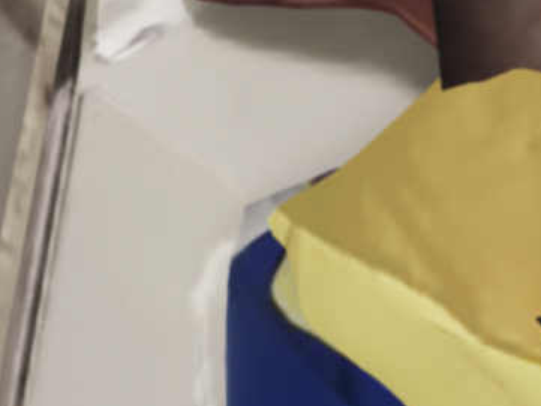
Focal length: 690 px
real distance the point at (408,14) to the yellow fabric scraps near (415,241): 3 cm.
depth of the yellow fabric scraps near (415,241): 9 cm.
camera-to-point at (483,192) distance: 8 cm.
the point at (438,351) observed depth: 8 cm.
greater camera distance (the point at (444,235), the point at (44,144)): The point at (44,144).
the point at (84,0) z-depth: 14 cm.
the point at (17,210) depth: 12 cm.
